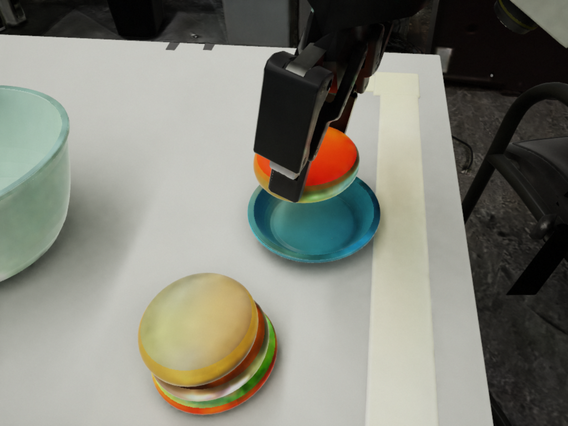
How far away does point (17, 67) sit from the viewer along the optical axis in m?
0.58

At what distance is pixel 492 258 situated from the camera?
55.09 inches

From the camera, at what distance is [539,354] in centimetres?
117.8

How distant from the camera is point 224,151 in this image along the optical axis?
445 millimetres

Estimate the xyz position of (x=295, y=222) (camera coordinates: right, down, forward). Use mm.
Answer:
(9, 7, 371)

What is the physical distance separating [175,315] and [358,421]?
109mm

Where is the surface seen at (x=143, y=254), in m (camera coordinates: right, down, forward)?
(-0.098, 0.029, 0.356)

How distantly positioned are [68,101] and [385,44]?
336mm

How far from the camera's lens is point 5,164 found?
39.9cm

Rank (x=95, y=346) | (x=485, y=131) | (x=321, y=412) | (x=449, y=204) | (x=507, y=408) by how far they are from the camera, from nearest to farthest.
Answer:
(x=321, y=412), (x=95, y=346), (x=449, y=204), (x=507, y=408), (x=485, y=131)

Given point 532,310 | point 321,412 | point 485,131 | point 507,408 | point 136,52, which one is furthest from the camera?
point 485,131

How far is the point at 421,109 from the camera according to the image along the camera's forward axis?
1.600 ft

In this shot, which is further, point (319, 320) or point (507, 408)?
point (507, 408)

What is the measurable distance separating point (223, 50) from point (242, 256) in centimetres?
32.8

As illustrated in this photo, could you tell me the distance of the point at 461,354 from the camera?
292 mm

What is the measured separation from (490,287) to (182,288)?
1.21 m

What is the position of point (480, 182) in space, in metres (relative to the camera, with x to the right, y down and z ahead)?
(0.384, -0.059, 1.000)

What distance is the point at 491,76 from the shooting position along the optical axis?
1983 millimetres

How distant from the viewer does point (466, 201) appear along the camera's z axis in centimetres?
105.0

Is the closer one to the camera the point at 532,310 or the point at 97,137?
the point at 97,137

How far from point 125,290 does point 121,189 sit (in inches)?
4.22

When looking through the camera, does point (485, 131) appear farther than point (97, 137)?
Yes

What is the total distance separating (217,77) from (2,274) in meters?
0.31
